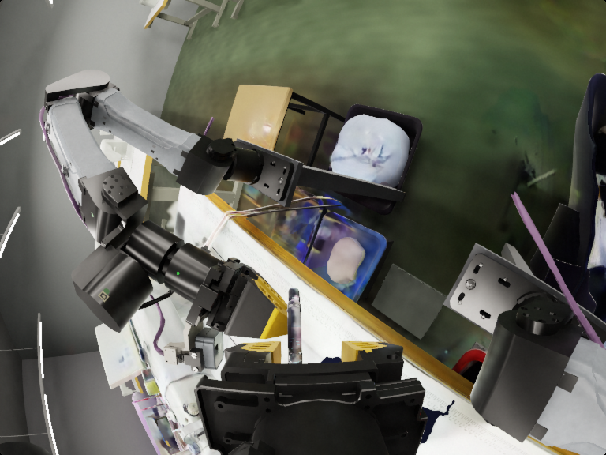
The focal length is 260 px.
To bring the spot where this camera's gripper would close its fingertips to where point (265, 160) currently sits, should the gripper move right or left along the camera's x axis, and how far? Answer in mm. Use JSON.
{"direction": "left", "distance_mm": 74}

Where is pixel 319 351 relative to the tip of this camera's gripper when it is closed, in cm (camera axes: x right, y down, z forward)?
(2.3, 12.1, 23.1)

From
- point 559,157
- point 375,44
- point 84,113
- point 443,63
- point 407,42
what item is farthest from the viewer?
point 375,44

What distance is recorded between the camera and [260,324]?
23.3cm

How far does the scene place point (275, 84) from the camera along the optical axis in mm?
1647

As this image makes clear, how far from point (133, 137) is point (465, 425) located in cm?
65.0

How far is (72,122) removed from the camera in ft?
0.782

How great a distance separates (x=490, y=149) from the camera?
2.656ft

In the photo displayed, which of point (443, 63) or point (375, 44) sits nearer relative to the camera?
point (443, 63)

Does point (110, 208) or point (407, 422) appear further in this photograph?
point (110, 208)

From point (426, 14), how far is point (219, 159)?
1331 millimetres

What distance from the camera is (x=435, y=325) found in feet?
3.202

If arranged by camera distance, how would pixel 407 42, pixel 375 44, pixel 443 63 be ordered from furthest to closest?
pixel 375 44 → pixel 407 42 → pixel 443 63

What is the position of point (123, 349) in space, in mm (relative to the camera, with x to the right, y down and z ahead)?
(-378, 257, 415)

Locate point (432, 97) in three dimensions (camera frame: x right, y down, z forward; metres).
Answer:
(0.574, -0.574, 0.954)

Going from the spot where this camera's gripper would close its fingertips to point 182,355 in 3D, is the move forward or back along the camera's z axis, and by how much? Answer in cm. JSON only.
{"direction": "forward", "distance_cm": 5.4}

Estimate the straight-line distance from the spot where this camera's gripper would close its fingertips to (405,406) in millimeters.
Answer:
104

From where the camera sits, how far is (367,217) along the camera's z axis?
1214mm

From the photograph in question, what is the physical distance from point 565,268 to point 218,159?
2.707ft

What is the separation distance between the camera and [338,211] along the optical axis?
1.328 metres

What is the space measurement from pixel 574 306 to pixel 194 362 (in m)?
0.340

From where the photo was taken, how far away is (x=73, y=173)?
220mm

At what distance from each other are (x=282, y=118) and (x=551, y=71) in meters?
1.167

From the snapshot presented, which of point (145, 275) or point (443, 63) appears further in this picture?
point (443, 63)

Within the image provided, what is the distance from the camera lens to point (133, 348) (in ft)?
1.382

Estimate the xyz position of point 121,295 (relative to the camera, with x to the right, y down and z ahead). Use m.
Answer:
(-0.164, 0.061, 0.191)

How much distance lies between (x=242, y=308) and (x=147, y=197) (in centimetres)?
148.3
